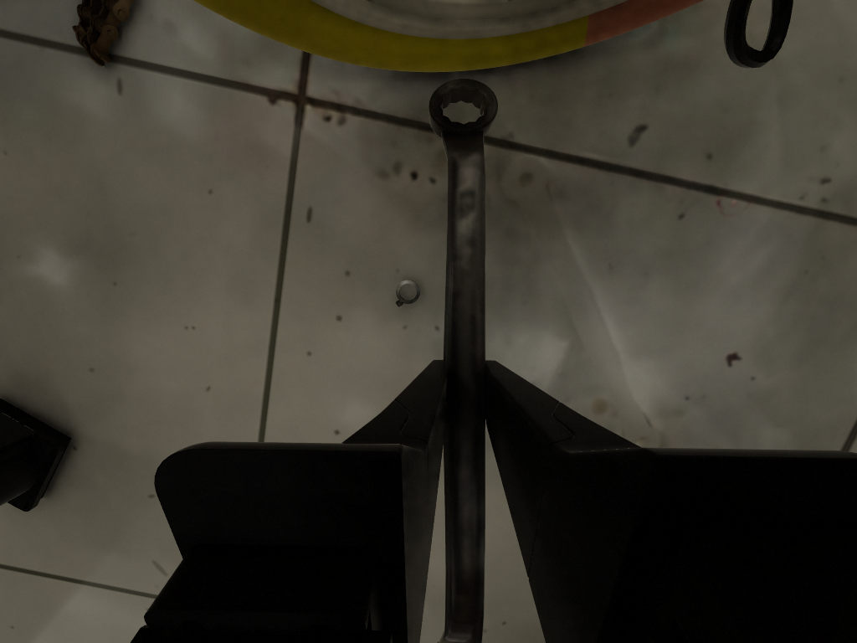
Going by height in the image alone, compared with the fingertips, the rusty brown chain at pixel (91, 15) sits higher.
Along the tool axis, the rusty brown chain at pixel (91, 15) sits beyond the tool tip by 5.0 in.
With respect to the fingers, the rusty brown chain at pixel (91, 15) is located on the left.
